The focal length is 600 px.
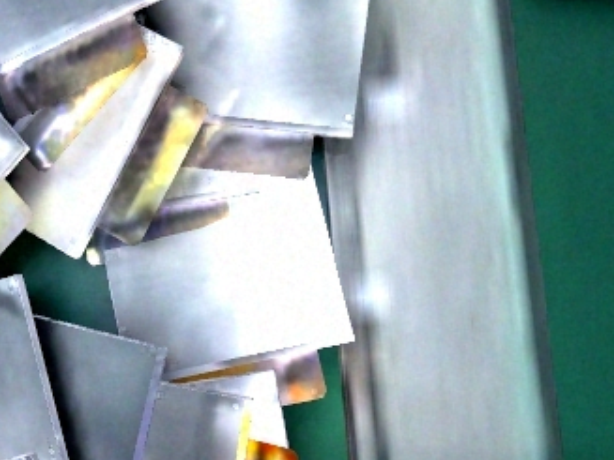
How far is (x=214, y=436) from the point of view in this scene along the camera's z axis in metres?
0.121

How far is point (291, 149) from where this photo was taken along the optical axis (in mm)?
133

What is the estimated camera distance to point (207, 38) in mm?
134

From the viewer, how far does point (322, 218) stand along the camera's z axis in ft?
0.435

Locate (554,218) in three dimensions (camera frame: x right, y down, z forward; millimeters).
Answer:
(60, -3, 159)

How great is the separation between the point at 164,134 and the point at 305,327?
5.1 cm

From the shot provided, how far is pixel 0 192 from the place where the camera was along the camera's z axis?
0.373 feet

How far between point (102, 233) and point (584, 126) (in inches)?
4.82

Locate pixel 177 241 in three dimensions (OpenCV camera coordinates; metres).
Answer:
(-0.029, 0.003, 0.132)

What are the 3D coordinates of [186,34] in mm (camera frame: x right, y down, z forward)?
(-28, -44, 134)

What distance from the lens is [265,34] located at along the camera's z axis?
0.134 metres

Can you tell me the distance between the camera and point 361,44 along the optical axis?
0.440ft

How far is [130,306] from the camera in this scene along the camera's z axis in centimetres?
13.0

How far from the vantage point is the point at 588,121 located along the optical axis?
0.535 ft

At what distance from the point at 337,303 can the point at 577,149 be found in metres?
0.077

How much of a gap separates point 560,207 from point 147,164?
4.04 inches

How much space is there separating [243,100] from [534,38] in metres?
0.080
